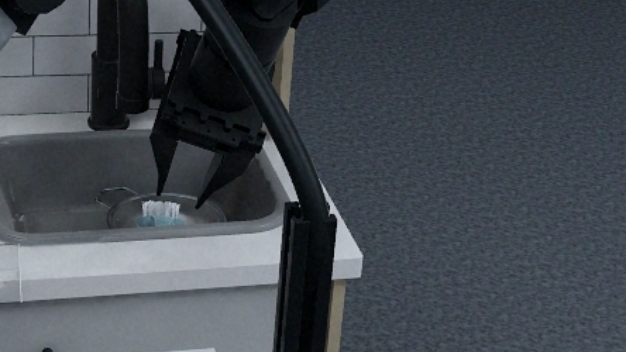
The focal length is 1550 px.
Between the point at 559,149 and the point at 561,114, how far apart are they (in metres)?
0.160

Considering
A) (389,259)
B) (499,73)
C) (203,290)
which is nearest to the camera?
(203,290)

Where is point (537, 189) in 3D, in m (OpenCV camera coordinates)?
(0.392, 0.023, 2.724)

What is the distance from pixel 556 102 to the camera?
3.065m

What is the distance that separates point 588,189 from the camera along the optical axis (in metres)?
2.739

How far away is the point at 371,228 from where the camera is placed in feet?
8.365

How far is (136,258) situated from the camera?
1.158 meters

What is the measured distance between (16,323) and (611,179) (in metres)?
1.804

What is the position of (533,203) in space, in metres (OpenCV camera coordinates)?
(0.378, 0.047, 2.675)

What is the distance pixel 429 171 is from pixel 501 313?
18.31 inches

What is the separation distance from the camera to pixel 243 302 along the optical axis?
118.6cm

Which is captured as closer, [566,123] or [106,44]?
[106,44]

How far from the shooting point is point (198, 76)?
1.172 metres

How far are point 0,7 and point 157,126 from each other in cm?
33.8

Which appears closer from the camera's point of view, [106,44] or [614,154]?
[106,44]

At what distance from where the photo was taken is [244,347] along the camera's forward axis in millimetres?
1206

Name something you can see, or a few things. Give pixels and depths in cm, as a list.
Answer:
- tap (157,76): 133.7 cm

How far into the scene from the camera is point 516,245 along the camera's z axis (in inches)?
99.94
